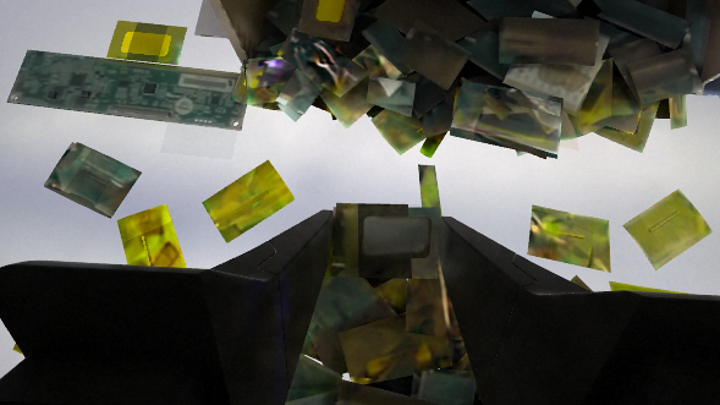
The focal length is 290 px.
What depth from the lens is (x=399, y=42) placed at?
0.467 feet

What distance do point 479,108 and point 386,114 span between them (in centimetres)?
4.5

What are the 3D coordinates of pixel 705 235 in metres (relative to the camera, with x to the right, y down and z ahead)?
(0.187, 0.018, 0.148)

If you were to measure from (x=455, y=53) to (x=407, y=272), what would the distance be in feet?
0.345

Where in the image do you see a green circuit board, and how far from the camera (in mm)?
(179,87), 169 mm

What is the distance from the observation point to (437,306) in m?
0.124

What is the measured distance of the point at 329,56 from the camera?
14.0cm

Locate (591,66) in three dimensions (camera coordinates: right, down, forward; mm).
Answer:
(108, -63, 129)

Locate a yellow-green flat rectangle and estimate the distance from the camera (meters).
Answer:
[252, 198], 0.155 meters

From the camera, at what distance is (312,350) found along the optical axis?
130mm

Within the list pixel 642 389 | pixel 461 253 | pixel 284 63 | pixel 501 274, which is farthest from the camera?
pixel 284 63

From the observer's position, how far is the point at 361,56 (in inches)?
5.82

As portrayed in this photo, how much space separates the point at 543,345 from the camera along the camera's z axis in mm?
52

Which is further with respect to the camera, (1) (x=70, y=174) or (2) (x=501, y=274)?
(1) (x=70, y=174)

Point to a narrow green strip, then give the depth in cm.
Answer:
(430, 180), 15.5 cm

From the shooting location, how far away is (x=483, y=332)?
0.073 meters

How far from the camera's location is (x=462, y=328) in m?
0.085

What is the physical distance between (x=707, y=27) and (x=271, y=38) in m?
0.235

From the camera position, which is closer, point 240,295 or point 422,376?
point 240,295

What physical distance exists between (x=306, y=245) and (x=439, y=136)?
3.89 inches
